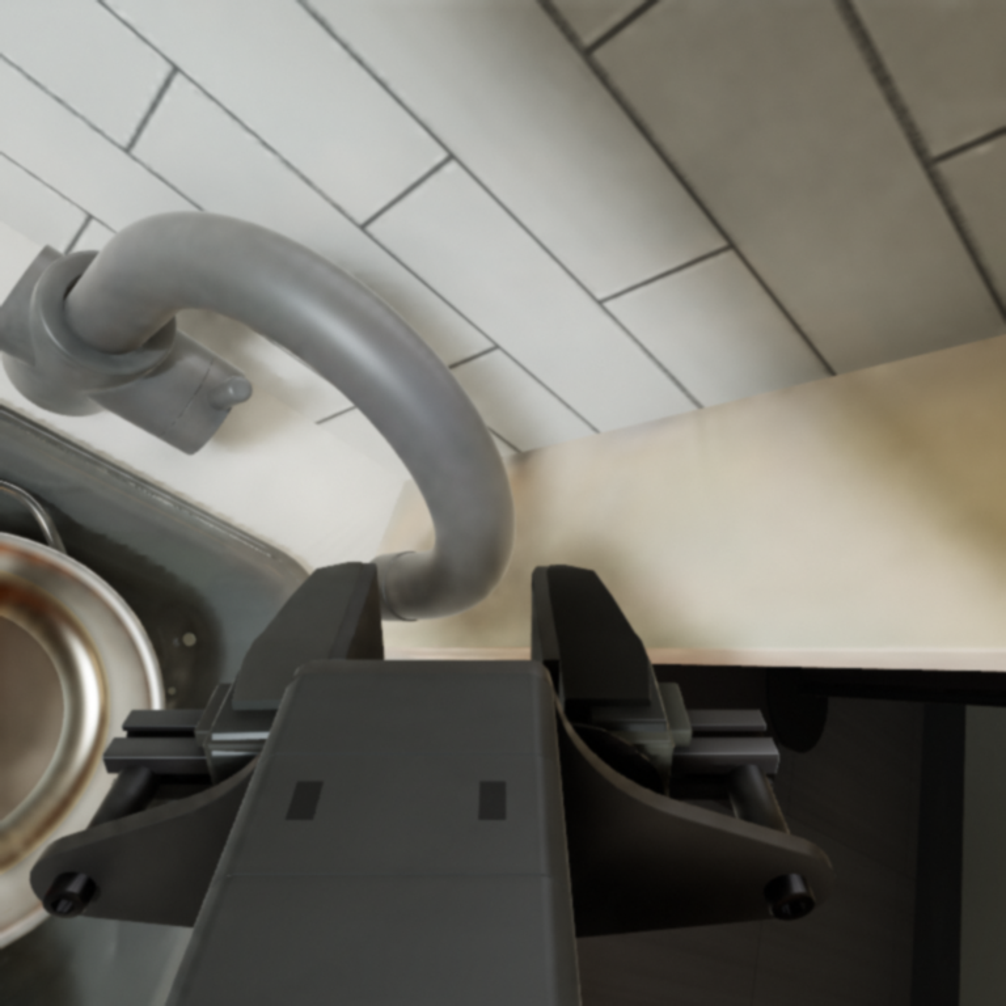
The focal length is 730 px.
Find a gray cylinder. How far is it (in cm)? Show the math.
Pixel: (218, 397)
Edge pixels: (181, 451), (236, 367)
Size in pixels = √((236 - 181)² + (451 - 367)²) = 100 px
True size ≈ 3.1 cm
Distance = focal length · true size / size in pixels = 730 · 3.1 / 100 = 22.6 cm
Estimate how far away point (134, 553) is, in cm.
26.4
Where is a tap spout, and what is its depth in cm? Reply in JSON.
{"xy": [290, 284], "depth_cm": 14.0}
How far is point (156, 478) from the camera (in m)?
0.25
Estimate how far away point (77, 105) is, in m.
0.17
